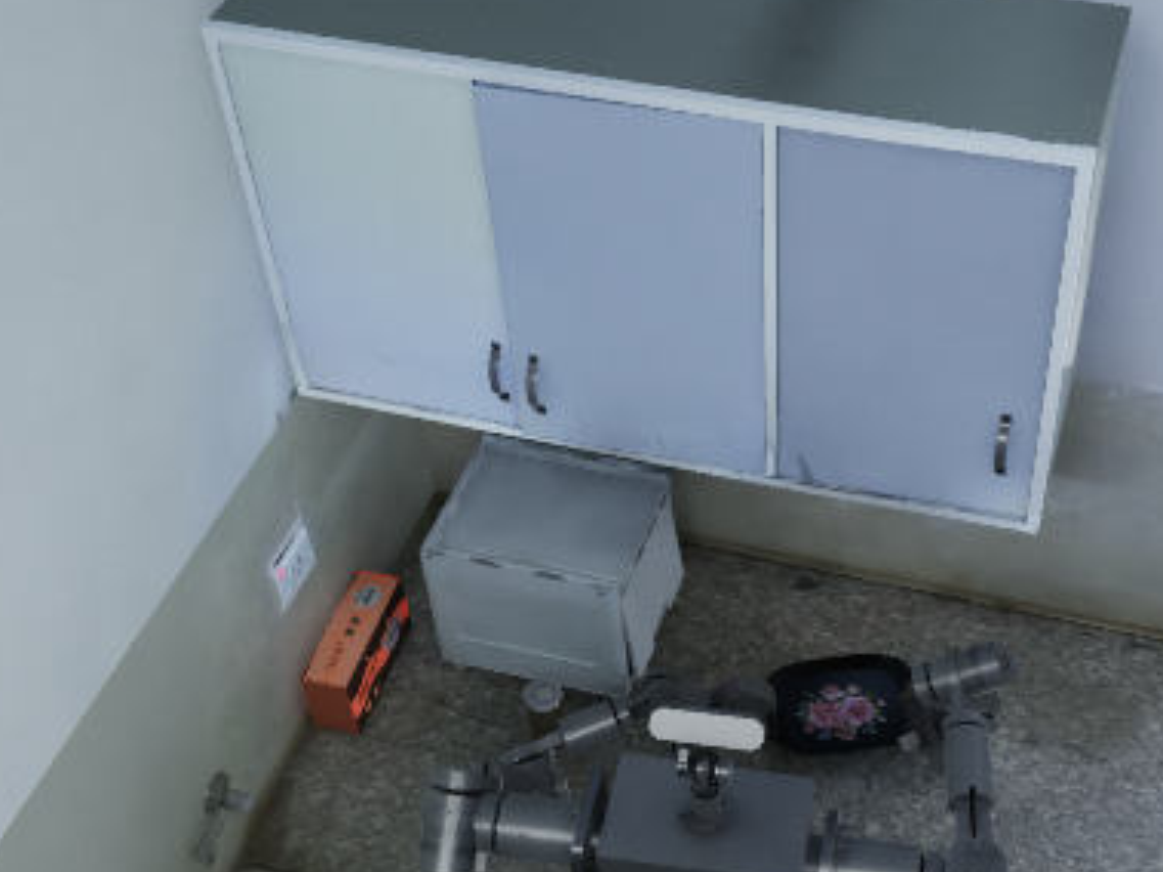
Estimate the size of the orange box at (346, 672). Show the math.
Real size ~ 29.9 cm
Edges: (320, 727), (394, 577)
Apparent size = sqrt((394 - 320)**2 + (727 - 577)**2) = 167 px
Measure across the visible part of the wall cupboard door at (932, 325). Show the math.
Real size ~ 38.2 cm
Edges: (779, 304), (1052, 342)
Apparent size = sqrt((1052 - 779)**2 + (342 - 304)**2) = 276 px
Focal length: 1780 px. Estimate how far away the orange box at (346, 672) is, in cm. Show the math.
Depth = focal length * real size / apparent size = 1780 * 29.9 / 167 = 318.7 cm
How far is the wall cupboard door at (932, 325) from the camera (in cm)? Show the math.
Depth = focal length * real size / apparent size = 1780 * 38.2 / 276 = 246.4 cm
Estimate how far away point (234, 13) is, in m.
2.454
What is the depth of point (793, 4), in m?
2.445
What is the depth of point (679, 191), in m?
2.400
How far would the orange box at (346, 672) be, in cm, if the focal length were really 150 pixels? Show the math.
Depth = focal length * real size / apparent size = 150 * 29.9 / 167 = 26.9 cm
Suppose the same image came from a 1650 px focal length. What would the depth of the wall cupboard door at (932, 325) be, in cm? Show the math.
Depth = focal length * real size / apparent size = 1650 * 38.2 / 276 = 228.4 cm
